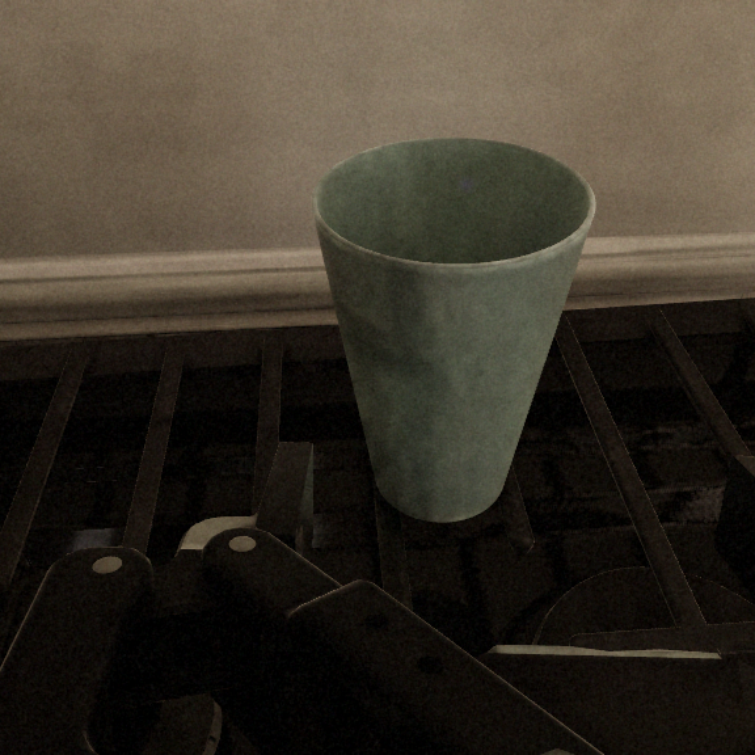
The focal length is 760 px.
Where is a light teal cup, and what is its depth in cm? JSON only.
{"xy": [438, 227], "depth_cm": 29.4}
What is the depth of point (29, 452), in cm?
38.8
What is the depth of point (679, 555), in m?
0.364
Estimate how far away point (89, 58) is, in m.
0.401
